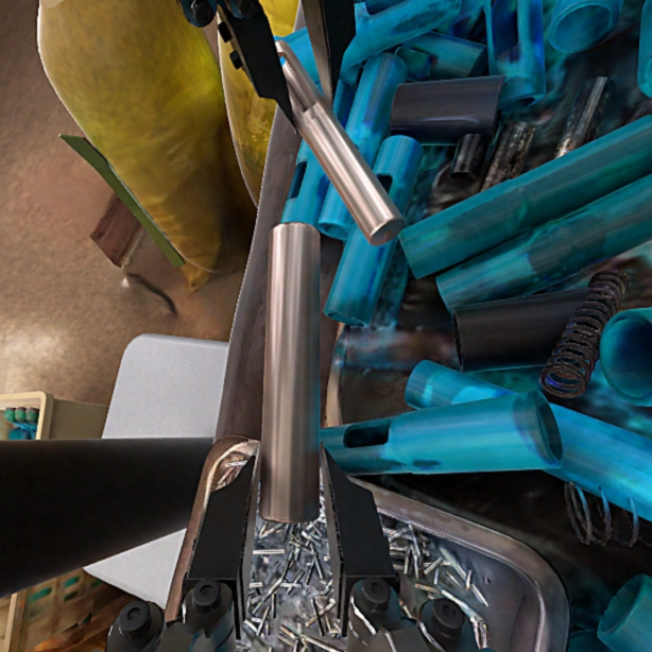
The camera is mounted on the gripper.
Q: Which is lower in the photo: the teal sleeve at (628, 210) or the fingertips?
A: the fingertips
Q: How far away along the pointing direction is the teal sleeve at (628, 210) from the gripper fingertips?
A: about 5.3 centimeters
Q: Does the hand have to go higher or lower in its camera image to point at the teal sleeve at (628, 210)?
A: up
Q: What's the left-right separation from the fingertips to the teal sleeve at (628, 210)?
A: right by 14.5 centimeters
